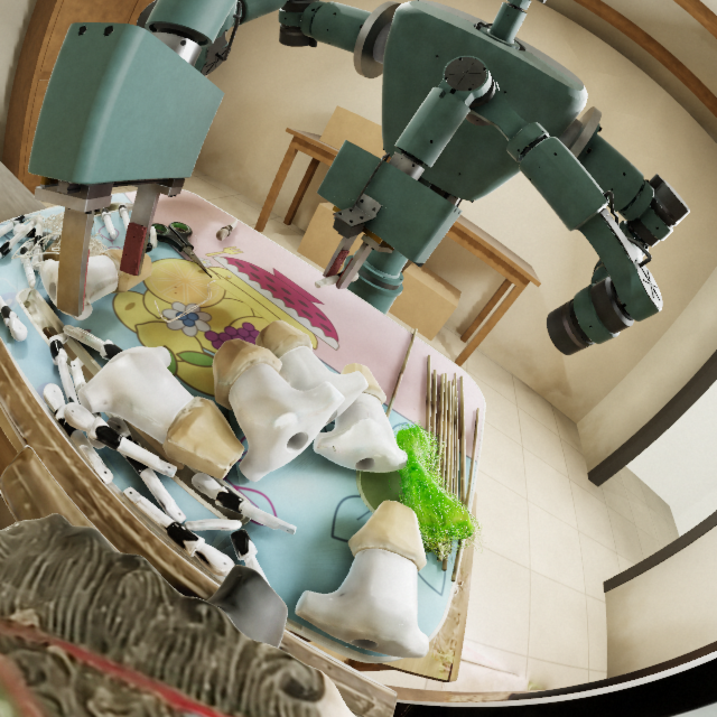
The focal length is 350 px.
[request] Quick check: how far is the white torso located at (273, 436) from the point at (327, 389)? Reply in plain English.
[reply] Best guess: 4.4 centimetres.
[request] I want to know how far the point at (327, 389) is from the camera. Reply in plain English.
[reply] Roughly 21.9 centimetres.
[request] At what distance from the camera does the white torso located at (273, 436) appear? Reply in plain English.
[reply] The depth is 20.2 centimetres.
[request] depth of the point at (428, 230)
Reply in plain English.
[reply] It's about 33.1 centimetres away.
